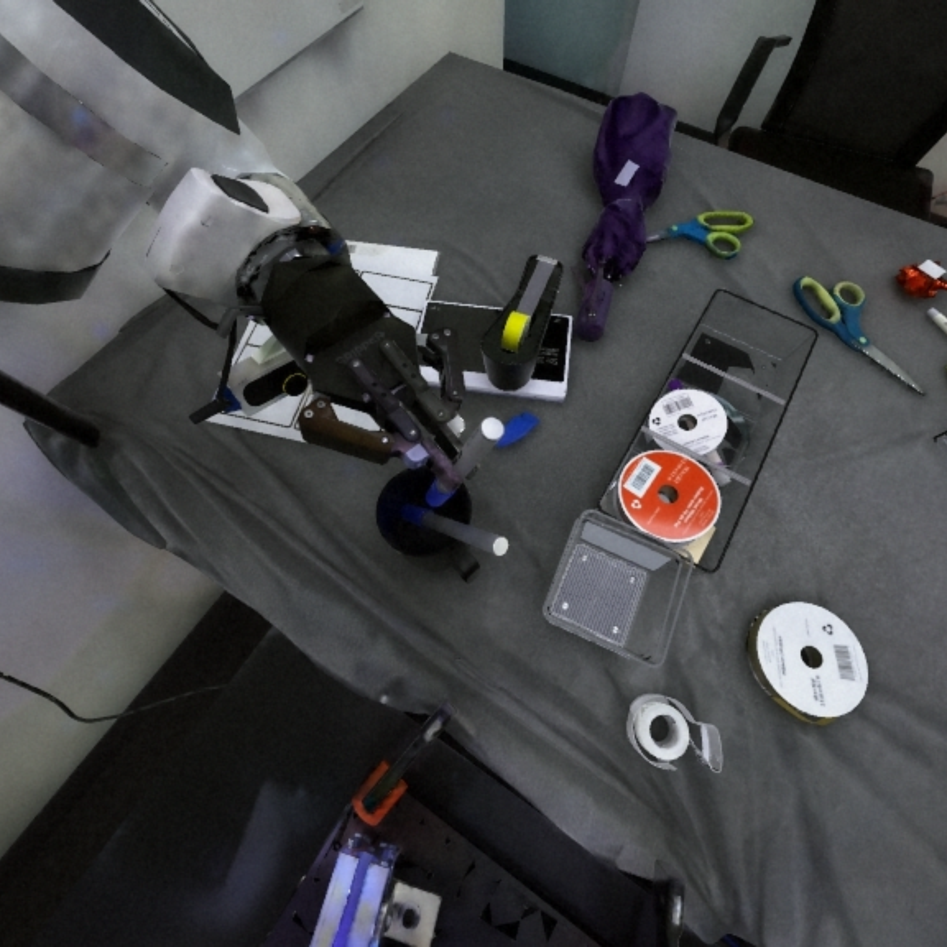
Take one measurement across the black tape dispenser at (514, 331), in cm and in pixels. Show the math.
Real size ≈ 16.3 cm
Edge pixels: (497, 387), (538, 255)
Size in pixels = √((538 − 497)² + (387 − 255)²) = 138 px
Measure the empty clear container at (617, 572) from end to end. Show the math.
Real size ≈ 10.2 cm
Edge pixels: (560, 561), (678, 613)
Size in pixels = √((678 − 560)² + (613 − 561)²) = 129 px
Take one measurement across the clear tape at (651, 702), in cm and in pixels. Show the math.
Real size ≈ 8.2 cm
Edge pixels: (626, 729), (719, 735)
Size in pixels = √((719 − 626)² + (735 − 729)²) = 93 px
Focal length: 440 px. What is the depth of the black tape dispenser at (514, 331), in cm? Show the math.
Depth = focal length × real size / size in pixels = 440 × 16.3 / 138 = 52.0 cm
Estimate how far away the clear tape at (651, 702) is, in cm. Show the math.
Depth = focal length × real size / size in pixels = 440 × 8.2 / 93 = 38.8 cm
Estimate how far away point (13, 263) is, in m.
0.230
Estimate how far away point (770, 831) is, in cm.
37.9
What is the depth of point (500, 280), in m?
0.608
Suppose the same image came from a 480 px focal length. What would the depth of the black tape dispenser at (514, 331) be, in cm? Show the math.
Depth = focal length × real size / size in pixels = 480 × 16.3 / 138 = 56.7 cm
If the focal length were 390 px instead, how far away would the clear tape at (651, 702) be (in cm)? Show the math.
Depth = focal length × real size / size in pixels = 390 × 8.2 / 93 = 34.4 cm
